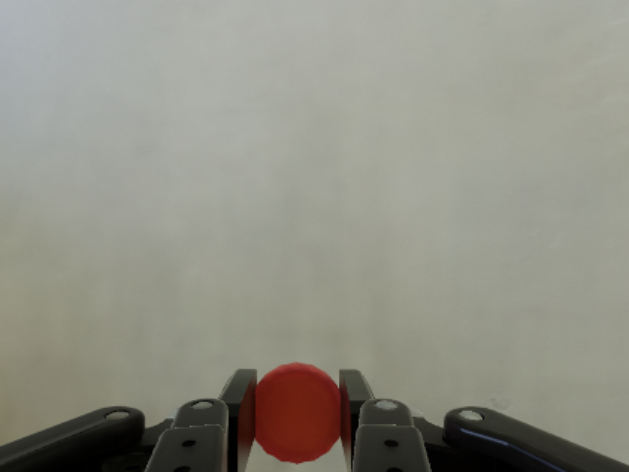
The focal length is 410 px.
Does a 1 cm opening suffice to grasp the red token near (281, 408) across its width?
No
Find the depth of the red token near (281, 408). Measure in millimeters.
Depth: 139 mm.
